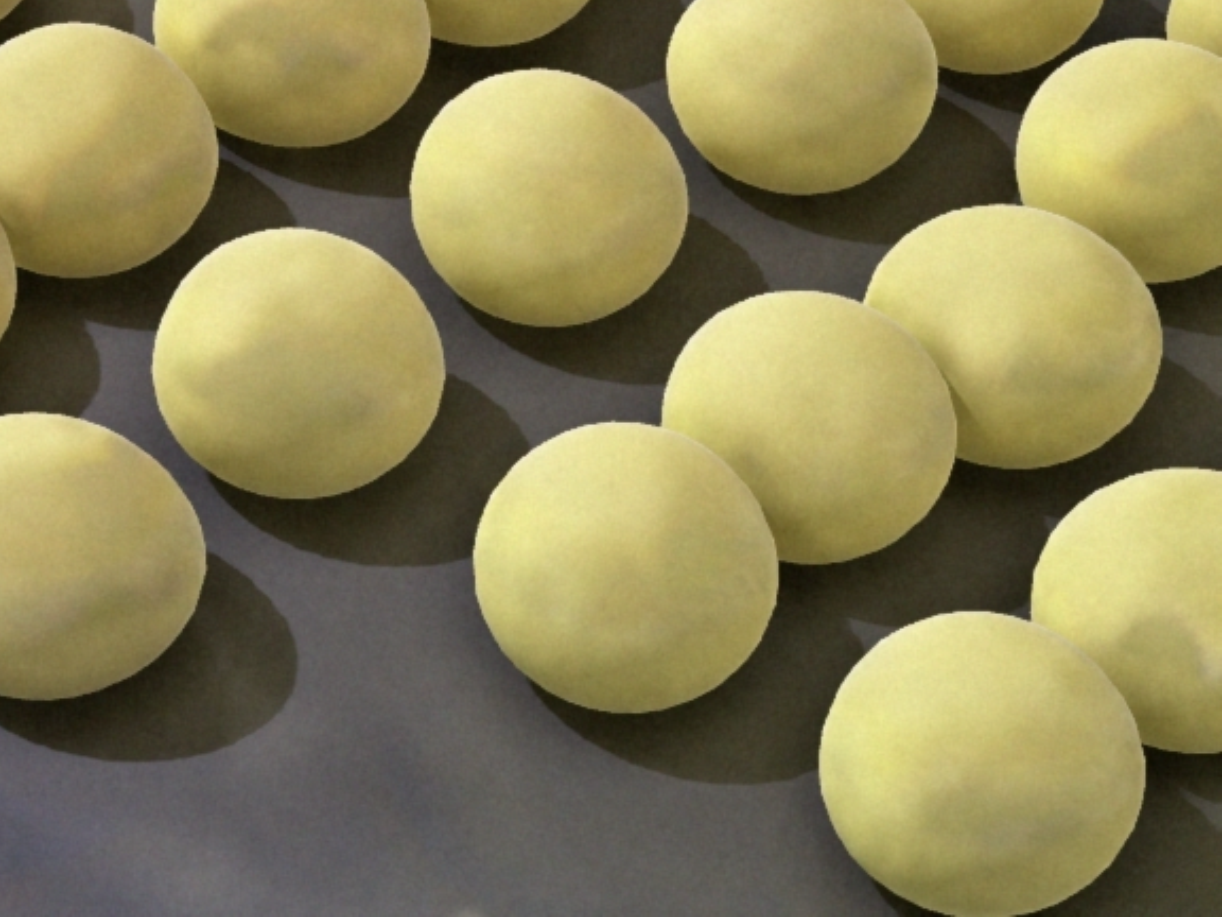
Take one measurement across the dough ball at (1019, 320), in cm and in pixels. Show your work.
Real span: about 3.3 cm
Opposite edges: (953, 210), (1097, 447)
Apparent span = sqrt((1097 - 953)^2 + (447 - 210)^2) = 277 px
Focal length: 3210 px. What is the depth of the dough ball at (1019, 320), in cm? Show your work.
Depth = focal length * real span / apparent span = 3210 * 3.3 / 277 = 38.2 cm
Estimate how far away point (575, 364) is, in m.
0.39
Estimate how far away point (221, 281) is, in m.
0.36
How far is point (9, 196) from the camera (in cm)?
38.0
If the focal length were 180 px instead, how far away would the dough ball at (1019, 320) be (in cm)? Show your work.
Depth = focal length * real span / apparent span = 180 * 3.3 / 277 = 2.1 cm
